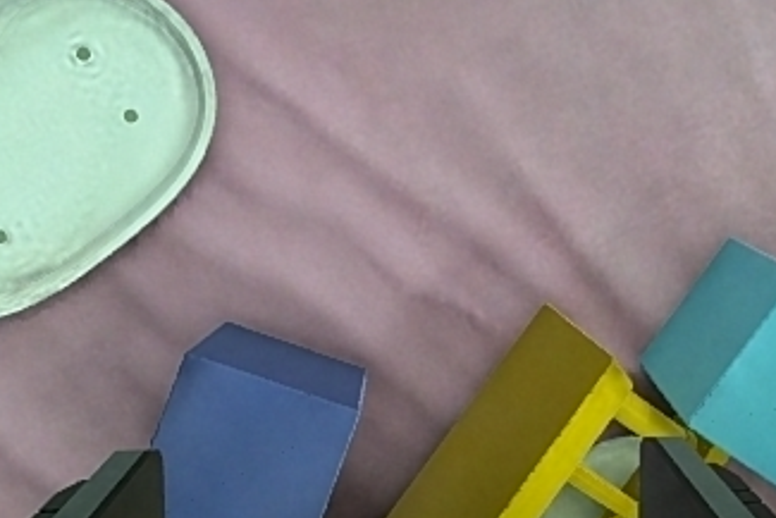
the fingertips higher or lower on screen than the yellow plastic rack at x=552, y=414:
Lower
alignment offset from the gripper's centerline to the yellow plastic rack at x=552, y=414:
Right: 52 mm / down: 39 mm
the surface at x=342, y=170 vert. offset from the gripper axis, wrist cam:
Up: 48 mm
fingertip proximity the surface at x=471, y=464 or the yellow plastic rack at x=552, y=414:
The yellow plastic rack at x=552, y=414
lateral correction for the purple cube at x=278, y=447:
Left
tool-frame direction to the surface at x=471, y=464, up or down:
Down
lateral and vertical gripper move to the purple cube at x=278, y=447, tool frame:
Left: 48 mm / down: 49 mm
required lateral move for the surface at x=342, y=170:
Left
